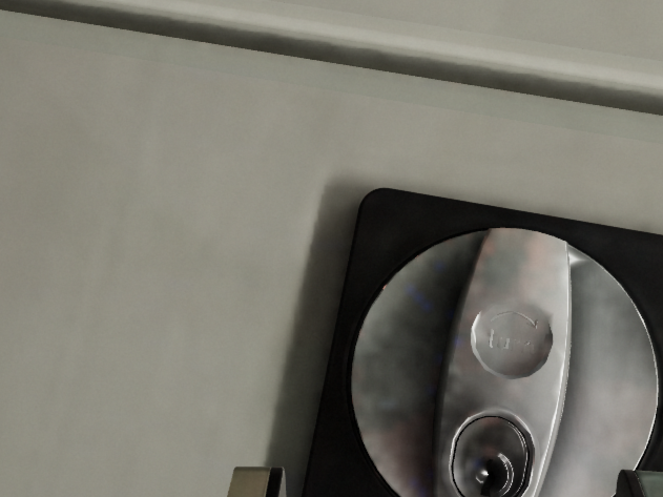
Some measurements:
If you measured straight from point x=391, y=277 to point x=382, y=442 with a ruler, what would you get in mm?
41 millimeters
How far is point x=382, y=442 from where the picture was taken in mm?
260 millimeters
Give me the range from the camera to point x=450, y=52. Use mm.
283 millimeters
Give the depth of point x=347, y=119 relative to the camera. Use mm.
282 millimeters
